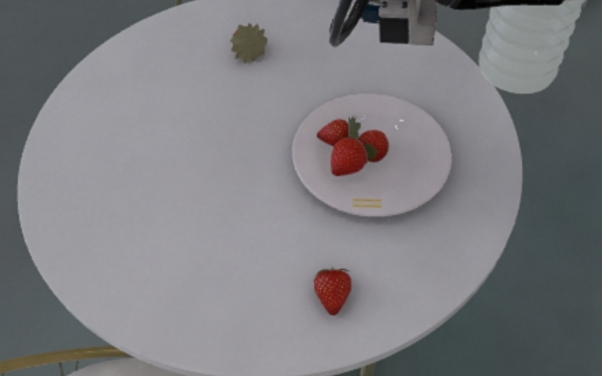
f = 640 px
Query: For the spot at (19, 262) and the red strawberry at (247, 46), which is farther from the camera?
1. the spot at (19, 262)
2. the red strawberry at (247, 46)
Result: 1.
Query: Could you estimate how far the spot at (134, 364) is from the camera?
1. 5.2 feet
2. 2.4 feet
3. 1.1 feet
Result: 2.
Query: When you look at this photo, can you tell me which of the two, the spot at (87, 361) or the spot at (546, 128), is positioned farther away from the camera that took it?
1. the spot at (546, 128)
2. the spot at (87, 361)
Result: 1.
